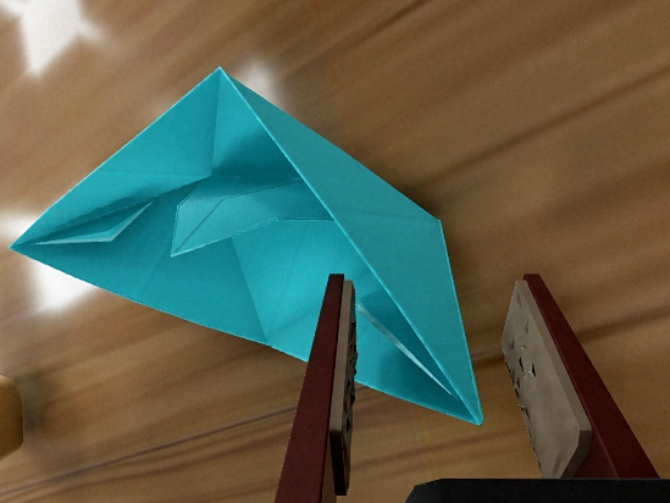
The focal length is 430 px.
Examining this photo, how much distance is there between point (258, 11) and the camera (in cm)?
19.7

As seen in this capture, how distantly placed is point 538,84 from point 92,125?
0.23 metres

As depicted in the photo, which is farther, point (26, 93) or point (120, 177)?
point (26, 93)

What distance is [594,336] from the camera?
12.0cm

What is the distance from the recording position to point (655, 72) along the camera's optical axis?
116 millimetres

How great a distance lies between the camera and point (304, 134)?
124mm

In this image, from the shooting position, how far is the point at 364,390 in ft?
0.52

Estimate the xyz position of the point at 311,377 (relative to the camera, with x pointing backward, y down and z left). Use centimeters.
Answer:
(-7.7, 2.2, 0.4)

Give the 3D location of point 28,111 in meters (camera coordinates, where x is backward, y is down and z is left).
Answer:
(-0.289, -0.087, 0.188)

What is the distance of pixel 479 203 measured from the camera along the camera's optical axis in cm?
14.0

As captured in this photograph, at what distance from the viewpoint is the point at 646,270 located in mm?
114

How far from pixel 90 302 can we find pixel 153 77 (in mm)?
122

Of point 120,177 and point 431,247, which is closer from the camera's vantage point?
point 431,247

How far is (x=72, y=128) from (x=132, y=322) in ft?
0.40

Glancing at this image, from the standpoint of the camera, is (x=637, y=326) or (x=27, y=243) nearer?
(x=637, y=326)

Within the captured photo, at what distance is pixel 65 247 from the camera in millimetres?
180

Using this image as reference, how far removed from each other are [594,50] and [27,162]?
12.25 inches

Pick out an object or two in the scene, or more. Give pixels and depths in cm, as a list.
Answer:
- cyan paper boat (198,194): 15.6 cm
